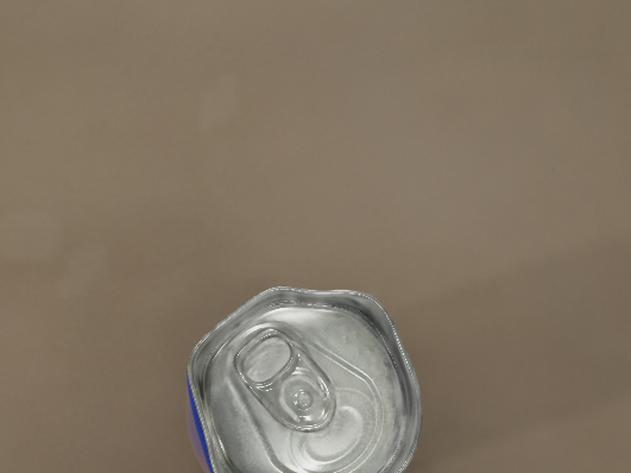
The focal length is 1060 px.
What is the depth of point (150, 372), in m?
0.36
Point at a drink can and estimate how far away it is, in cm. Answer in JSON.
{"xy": [273, 411], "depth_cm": 22.7}
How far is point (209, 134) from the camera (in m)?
0.38
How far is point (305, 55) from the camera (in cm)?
38.0
